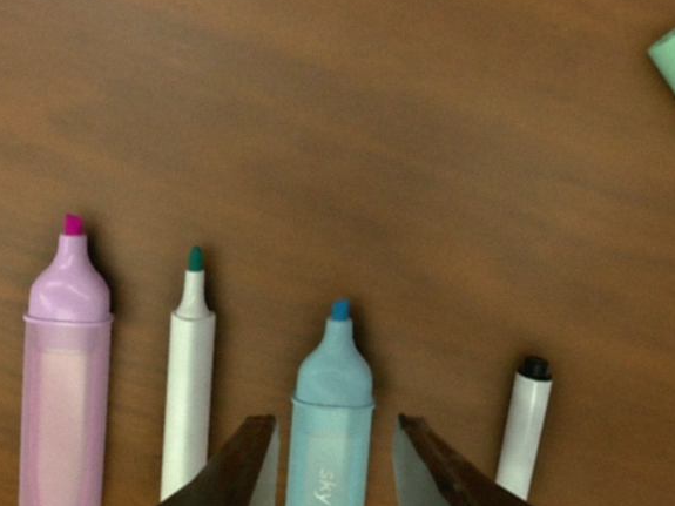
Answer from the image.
the point at <261, 442>/the blue highlighter at <322, 432> closer to camera:
the point at <261, 442>
the point at <328, 198> depth value:
0.183 m
range to the light purple highlighter at <55, 476>:
0.181 m
the point at <605, 324> camera range:
0.192 m
the point at <318, 249> distance from lens:
0.186 m
